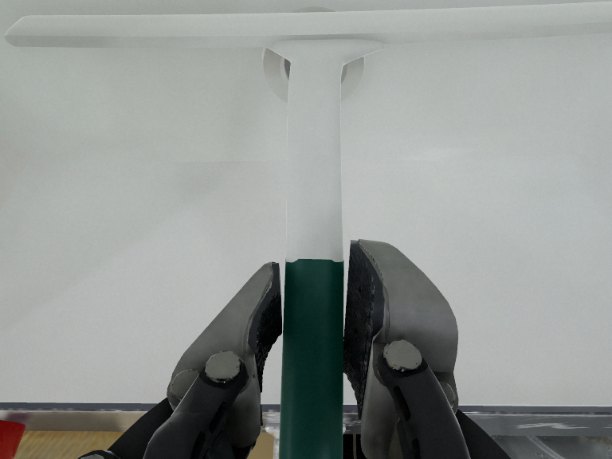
> Tell me how far it is between the surface at (454,92) and the squeegee located at (322,33). Report lengths in cm.
About 10.5 cm
> distance camera the squeegee located at (322,33)
Report lengths in cm.
About 14.6 cm
> Estimate the distance between the camera and the surface at (409,280). Report lengths in cm.
About 8.9 cm
> Which is nearer to us in this shot, the surface at (392,189) or the surface at (260,319)?
The surface at (260,319)
> Depth of the surface at (486,219) from the viewer, in cm?
About 22.8 cm
> What's the camera's distance to the surface at (454,92), in cm?
About 21.5 cm
